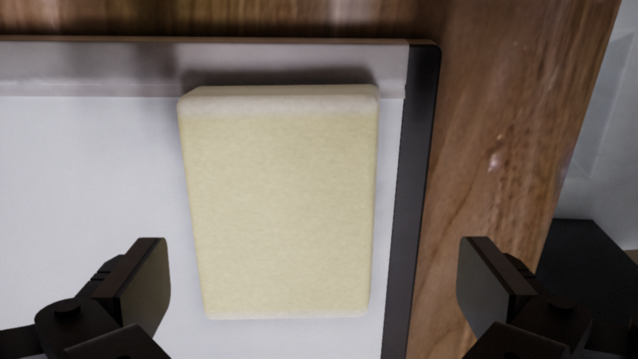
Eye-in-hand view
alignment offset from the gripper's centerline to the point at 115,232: 0.086 m left, 0.018 m down
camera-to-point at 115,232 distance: 0.222 m
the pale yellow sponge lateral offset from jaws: 0.024 m left
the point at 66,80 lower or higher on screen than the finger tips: higher
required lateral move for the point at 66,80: left
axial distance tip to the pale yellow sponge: 0.042 m
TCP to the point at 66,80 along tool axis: 0.054 m
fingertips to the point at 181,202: 0.084 m
